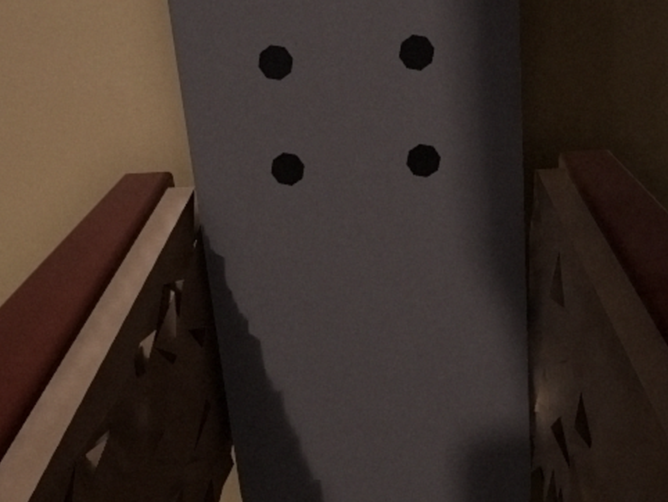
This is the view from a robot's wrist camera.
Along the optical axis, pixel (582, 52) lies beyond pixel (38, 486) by 5 centimetres.
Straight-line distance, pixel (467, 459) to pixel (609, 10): 4 centimetres.
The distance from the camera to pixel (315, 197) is 6 centimetres.
